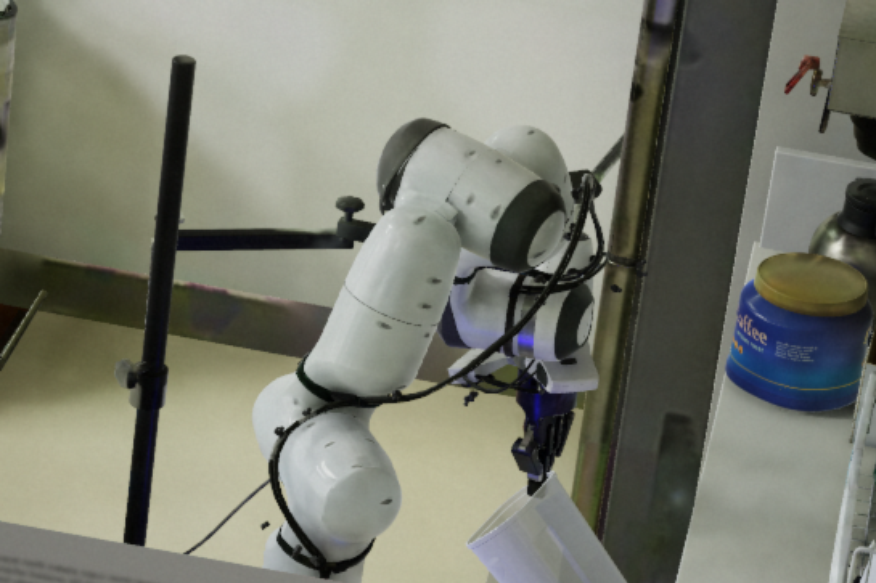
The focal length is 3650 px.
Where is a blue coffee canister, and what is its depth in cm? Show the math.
Position in the image: (794, 320)
Edge pixels: (736, 318), (867, 344)
Size in pixels = √((867 - 736)² + (344 - 318)²) = 134 px
True size ≈ 17.5 cm
Depth = focal length × true size / size in pixels = 3650 × 17.5 / 134 = 476.7 cm
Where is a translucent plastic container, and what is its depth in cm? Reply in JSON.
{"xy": [545, 554], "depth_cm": 436.2}
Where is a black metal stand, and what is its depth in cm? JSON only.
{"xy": [158, 304], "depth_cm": 414.8}
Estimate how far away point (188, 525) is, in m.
5.963
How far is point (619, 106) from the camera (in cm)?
620.8
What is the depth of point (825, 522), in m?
4.504
